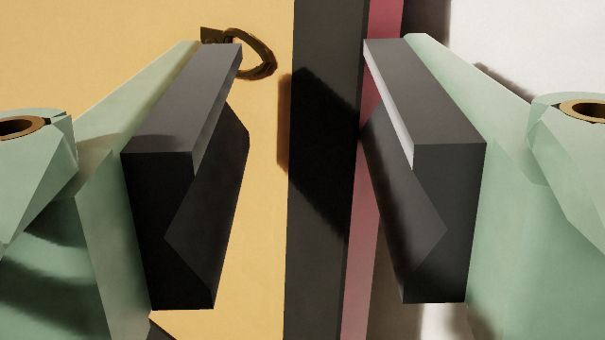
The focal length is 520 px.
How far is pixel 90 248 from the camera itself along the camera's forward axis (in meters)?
0.05

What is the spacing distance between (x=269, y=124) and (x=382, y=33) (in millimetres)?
35

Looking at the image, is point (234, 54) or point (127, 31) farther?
point (127, 31)

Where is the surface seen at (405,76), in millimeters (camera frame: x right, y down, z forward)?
(15, -14, 75)

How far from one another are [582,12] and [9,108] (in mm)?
228

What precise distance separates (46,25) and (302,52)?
12.3cm

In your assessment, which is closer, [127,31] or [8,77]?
[127,31]

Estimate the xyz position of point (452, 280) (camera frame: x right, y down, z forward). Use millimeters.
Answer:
(18, 13, 61)

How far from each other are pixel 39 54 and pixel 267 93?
0.400ft

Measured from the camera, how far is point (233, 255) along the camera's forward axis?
147mm

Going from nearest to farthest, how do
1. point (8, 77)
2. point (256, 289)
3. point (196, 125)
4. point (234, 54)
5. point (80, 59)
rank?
point (196, 125), point (234, 54), point (256, 289), point (80, 59), point (8, 77)

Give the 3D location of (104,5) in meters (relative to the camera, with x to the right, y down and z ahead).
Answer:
(-0.060, -0.050, 0.156)

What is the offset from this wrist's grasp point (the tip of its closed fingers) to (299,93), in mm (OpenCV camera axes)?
(-1, -2, 11)

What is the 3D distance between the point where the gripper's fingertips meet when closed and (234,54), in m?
0.02

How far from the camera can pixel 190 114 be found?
0.208 feet

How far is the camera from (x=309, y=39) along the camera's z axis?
0.349 feet

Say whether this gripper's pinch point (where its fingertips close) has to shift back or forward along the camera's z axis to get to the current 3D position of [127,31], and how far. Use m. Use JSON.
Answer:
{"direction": "forward", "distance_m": 0.051}

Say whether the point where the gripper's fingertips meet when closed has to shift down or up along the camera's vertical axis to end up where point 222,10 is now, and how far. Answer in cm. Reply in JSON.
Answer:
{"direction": "up", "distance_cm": 2.4}

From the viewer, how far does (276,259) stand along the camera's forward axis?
13.4cm

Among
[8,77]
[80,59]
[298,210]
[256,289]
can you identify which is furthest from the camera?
[8,77]

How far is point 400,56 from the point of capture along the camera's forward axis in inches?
3.35

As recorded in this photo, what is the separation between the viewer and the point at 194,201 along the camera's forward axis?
0.227 ft

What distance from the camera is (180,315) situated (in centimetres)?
17.8

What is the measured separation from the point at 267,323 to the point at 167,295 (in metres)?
0.09

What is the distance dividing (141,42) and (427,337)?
4.71 inches

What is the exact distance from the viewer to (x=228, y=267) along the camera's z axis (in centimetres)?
15.0

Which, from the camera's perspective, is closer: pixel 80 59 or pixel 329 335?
pixel 329 335
